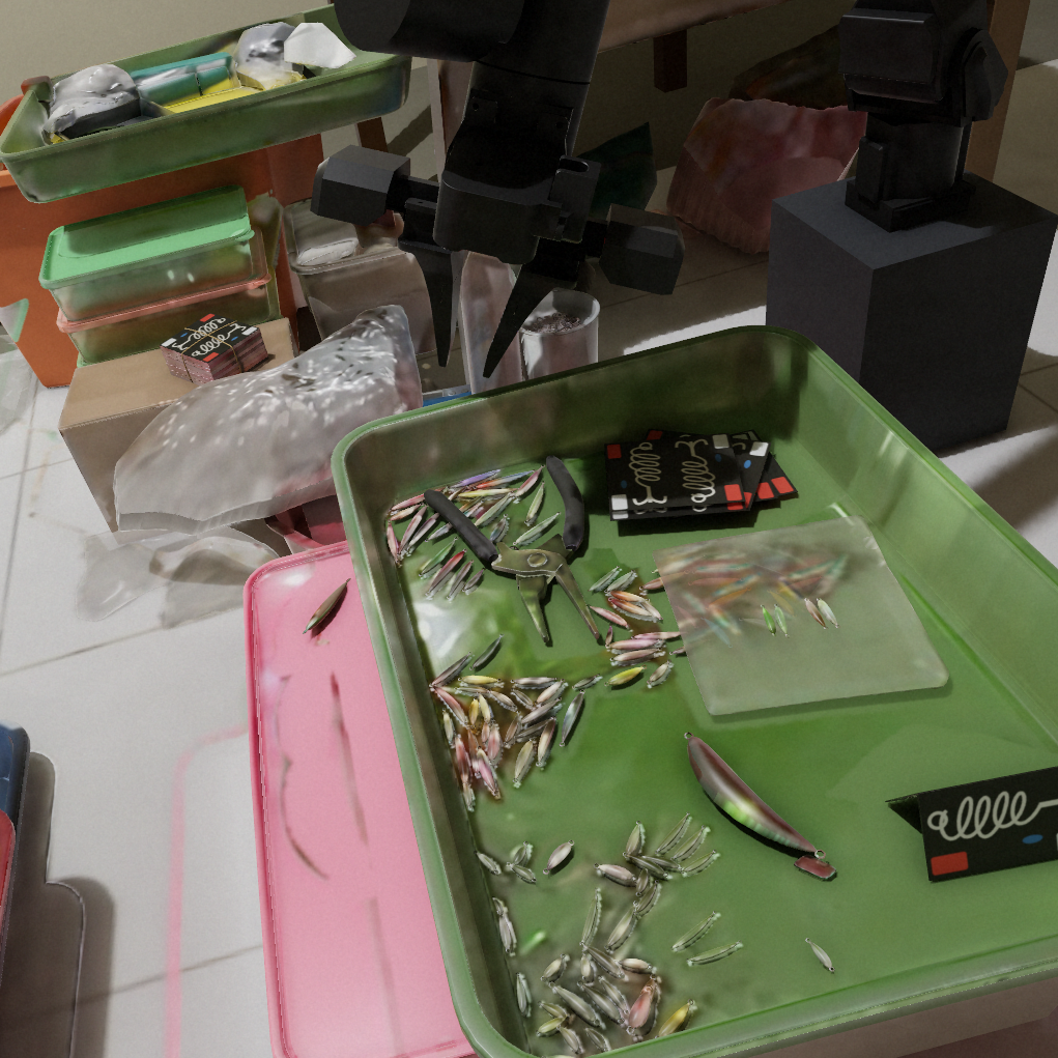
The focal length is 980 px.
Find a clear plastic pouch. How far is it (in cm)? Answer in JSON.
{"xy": [703, 604], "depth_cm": 45.7}
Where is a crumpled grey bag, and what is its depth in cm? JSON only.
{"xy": [97, 95], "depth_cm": 97.2}
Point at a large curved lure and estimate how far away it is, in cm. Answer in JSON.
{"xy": [723, 788], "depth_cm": 38.4}
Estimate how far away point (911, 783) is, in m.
0.383
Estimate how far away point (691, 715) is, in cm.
42.6
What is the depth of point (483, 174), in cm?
43.3
